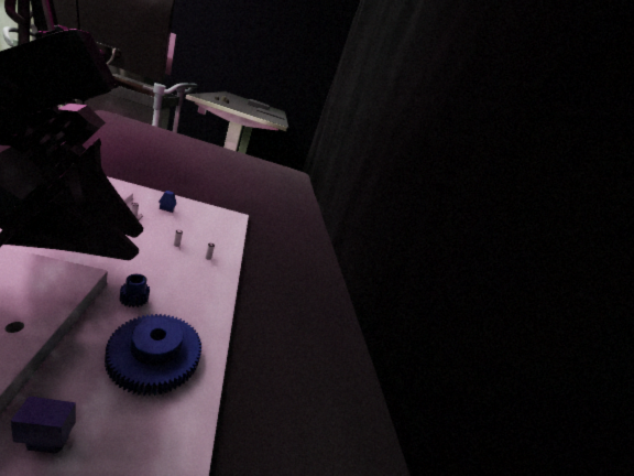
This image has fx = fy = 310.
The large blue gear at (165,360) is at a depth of 0.189 metres.
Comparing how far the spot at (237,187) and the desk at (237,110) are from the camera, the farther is the desk at (237,110).
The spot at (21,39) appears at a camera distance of 0.648 metres.
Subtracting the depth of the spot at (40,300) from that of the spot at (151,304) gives 0.054 metres.
